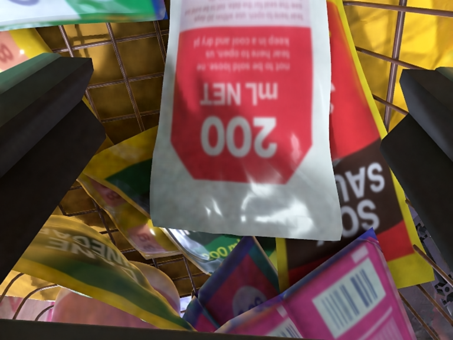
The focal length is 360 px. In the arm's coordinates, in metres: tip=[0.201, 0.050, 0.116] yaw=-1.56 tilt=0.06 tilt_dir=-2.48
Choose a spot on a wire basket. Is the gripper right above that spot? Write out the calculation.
Wire basket: at (401, 3)
Where the gripper would land: (241, 41)
Error right in the image ~ 0.064 m
Error up in the image ~ 0.010 m
Image right, in the arm's axes = (cos(yaw), sin(yaw)) = (cos(-1.56), sin(-1.56)) = (0.011, -1.000)
Image up, in the arm's axes = (-sin(yaw), cos(yaw)) = (1.000, 0.011)
Move = error right * image right + error up * image up = 0.064 * (0.011, -1.000) + 0.010 * (1.000, 0.011) = (0.011, -0.064) m
New position = tip + move = (0.201, 0.050) + (0.011, -0.064) = (0.212, -0.014) m
Distance to move = sqrt(0.011**2 + (-0.064)**2) = 0.065 m
Lined up (within 0.02 m)? 0.065 >= 0.02, so no
